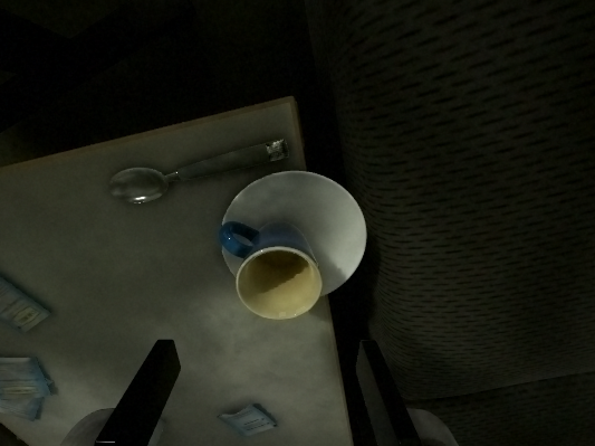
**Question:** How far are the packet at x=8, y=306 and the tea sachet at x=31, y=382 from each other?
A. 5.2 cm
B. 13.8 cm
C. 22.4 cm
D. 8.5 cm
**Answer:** B

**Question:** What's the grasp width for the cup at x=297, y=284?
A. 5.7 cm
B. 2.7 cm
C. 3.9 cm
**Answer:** A

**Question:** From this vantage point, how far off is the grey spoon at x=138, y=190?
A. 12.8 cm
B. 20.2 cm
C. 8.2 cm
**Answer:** B

